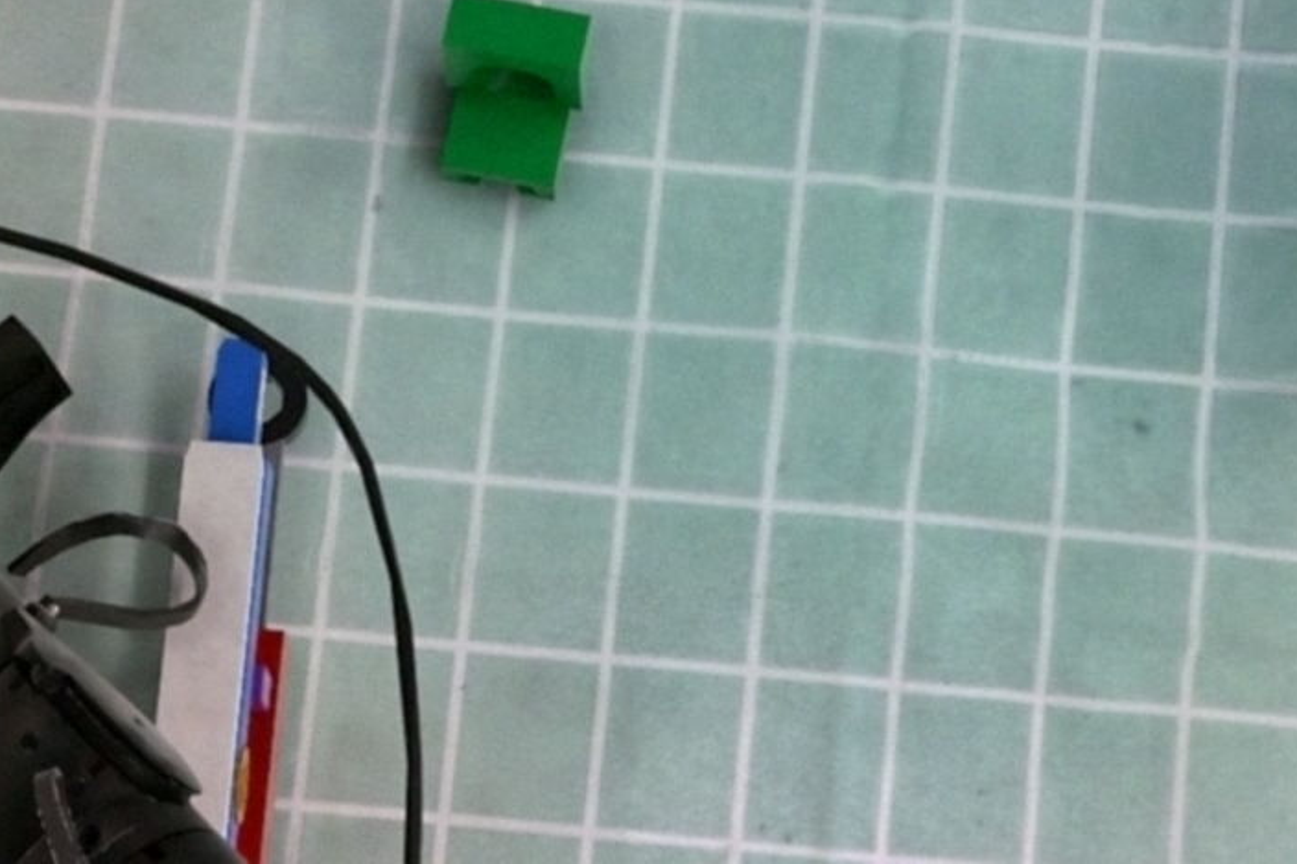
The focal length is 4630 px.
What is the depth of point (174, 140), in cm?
129.0
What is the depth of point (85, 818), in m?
1.030
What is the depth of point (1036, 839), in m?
1.237
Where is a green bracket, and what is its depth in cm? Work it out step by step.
Position in the image: (511, 115)
Edge pixels: (448, 84), (582, 110)
Size in pixels = sqrt((582 - 448)^2 + (110 - 84)^2) = 136 px
True size: about 3.8 cm
Depth = focal length * true size / size in pixels = 4630 * 3.8 / 136 = 129.4 cm
